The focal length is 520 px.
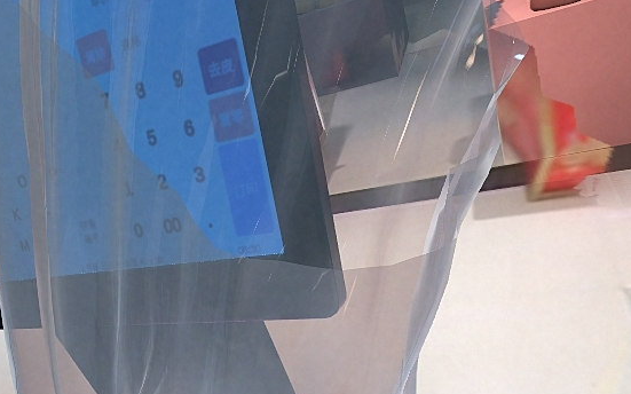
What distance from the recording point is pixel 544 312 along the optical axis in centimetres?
181.9

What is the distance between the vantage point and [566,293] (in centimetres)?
187.1

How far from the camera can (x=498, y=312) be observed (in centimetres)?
187.4

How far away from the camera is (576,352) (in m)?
1.637

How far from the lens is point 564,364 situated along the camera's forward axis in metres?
1.606
